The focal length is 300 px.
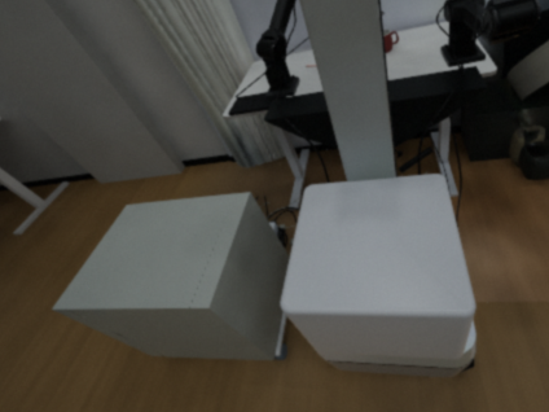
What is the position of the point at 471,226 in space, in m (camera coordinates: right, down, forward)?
(1.024, 0.098, 1.393)

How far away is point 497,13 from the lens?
0.52 meters

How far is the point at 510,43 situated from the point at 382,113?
1.37m

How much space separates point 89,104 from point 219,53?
1108 mm

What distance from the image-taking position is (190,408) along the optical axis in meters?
1.42

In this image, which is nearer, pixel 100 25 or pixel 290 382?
pixel 290 382

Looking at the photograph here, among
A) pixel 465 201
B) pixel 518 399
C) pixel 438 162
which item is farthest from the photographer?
pixel 438 162

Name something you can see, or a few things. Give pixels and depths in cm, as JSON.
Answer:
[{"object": "pale grey box", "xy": [161, 292], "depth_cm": 104.4}]

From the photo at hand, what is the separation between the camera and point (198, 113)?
7.421 feet

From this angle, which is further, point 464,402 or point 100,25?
point 100,25

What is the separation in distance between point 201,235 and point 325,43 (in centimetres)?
78.8

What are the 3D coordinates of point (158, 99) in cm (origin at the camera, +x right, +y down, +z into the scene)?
(-78.9, -78.2, 224.5)

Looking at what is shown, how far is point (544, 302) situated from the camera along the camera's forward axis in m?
1.08

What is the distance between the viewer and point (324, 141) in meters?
0.99

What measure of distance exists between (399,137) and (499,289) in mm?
861

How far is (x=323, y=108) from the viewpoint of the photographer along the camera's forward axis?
913 mm

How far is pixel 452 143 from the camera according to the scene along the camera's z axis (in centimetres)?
178.5

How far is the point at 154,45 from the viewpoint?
1.93 metres
